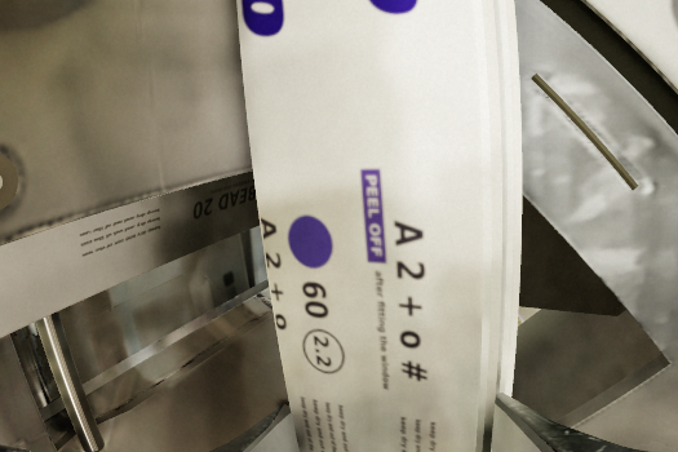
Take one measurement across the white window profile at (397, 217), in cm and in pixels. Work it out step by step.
Actual size ≈ 5.7 cm
Endpoints: (260, 228), (502, 209)
Apparent size = √((502 - 260)² + (228 - 209)²) = 243 px
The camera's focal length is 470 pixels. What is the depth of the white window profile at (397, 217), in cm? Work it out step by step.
Depth = focal length × actual size / apparent size = 470 × 5.7 / 243 = 11.0 cm
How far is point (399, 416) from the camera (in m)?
0.12
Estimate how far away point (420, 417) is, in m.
0.12
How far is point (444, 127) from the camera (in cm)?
9.0
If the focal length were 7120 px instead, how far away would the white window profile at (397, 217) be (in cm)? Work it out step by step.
Depth = focal length × actual size / apparent size = 7120 × 5.7 / 243 = 167.0 cm
